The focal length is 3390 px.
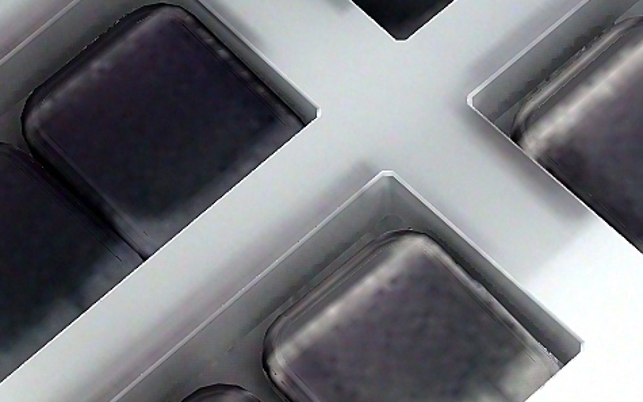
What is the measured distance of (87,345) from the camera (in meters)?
0.572

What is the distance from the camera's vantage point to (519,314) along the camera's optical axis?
583 mm

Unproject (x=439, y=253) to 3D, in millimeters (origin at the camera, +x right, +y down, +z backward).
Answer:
(20, 9, -583)

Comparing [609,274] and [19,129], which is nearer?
[609,274]

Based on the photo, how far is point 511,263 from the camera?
1.884ft

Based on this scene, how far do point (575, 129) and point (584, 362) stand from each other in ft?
0.155

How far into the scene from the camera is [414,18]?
60.3cm

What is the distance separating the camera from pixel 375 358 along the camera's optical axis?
1.887 feet

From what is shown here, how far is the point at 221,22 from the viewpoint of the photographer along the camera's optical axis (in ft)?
1.965

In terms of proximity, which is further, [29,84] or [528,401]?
[29,84]

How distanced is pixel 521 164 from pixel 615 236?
0.069ft

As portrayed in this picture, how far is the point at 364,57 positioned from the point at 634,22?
4.9cm

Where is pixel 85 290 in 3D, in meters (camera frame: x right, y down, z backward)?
(-0.041, 0.015, -0.584)

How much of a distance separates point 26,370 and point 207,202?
45 mm

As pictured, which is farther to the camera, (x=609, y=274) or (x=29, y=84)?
(x=29, y=84)

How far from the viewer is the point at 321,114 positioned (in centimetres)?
58.9

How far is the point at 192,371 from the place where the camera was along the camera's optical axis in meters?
0.583

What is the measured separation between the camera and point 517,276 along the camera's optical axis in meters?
0.573

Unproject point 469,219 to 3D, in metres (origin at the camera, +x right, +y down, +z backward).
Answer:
(0.025, 0.003, -0.578)

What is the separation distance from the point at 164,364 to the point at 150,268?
1.7 cm

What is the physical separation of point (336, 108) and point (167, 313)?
0.048 m
